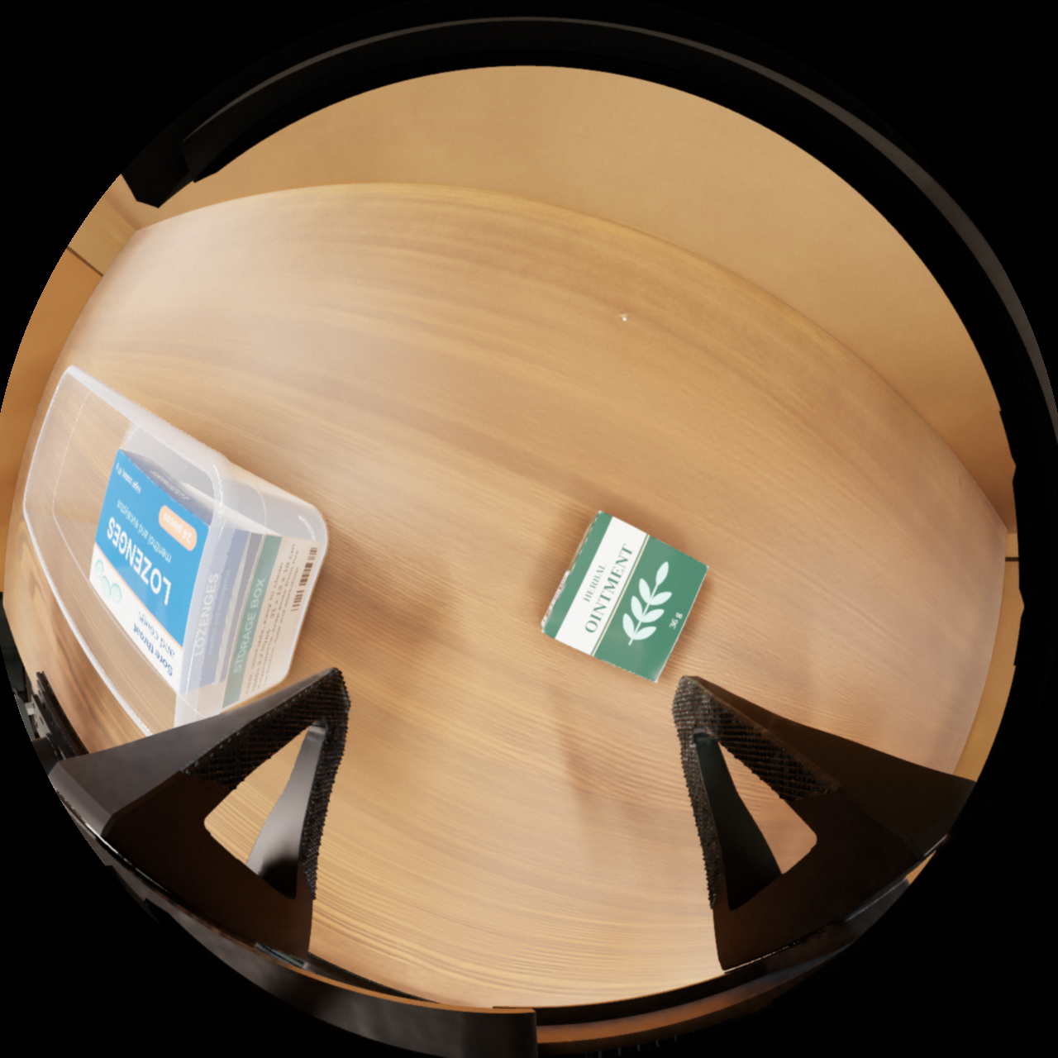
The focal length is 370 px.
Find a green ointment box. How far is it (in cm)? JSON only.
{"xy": [625, 616], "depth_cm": 16.8}
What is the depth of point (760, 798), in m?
0.17
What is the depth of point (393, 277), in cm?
21.5
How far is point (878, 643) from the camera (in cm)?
18.7
